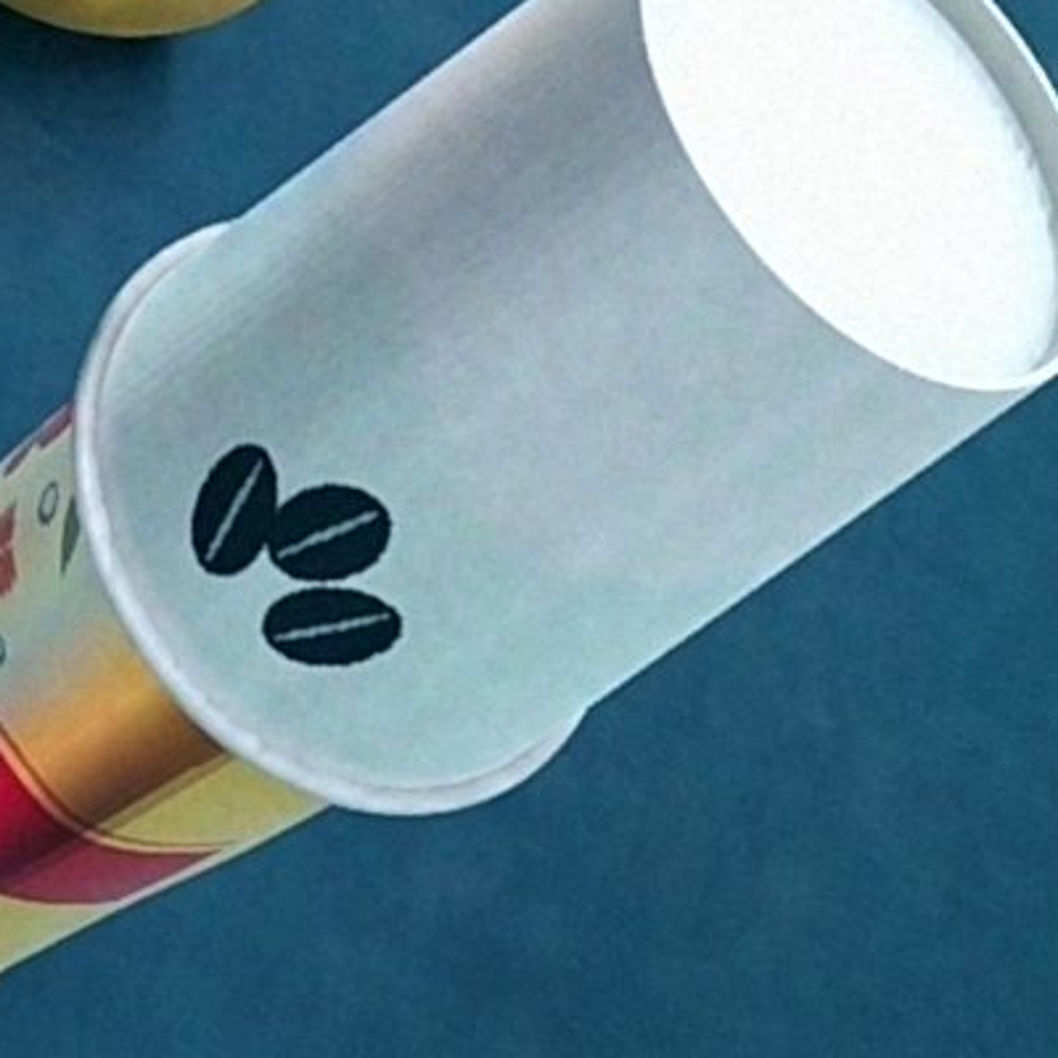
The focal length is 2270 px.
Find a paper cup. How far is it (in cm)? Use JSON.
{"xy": [450, 382], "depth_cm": 19.8}
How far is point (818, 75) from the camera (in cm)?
19.9
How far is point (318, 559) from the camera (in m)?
0.215
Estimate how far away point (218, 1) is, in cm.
44.1
